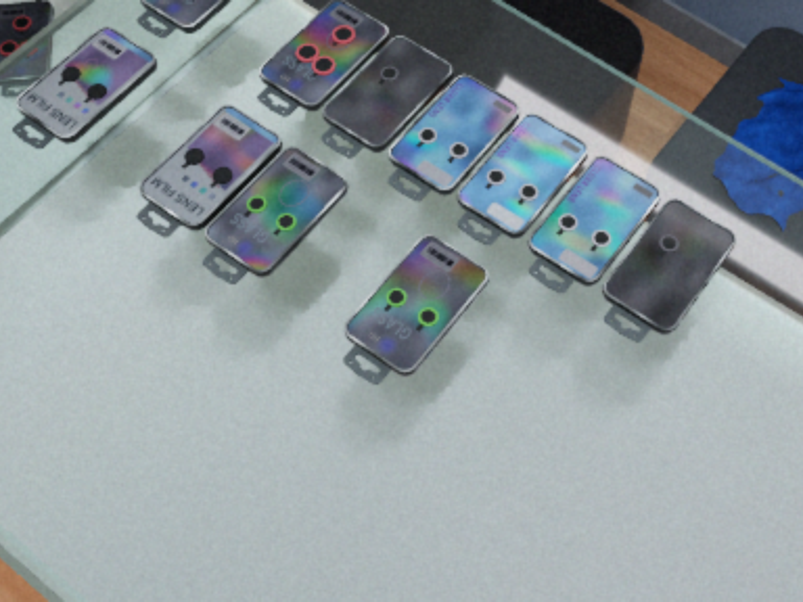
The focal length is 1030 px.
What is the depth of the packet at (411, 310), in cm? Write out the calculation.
Real size ≈ 10.7 cm
Edges: (357, 375), (460, 252)
Size in pixels = √((460 - 357)² + (375 - 252)²) = 160 px
Depth = focal length × real size / size in pixels = 1030 × 10.7 / 160 = 68.9 cm
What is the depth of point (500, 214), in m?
0.699
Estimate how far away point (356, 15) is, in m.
0.774
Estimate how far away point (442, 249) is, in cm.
68.5
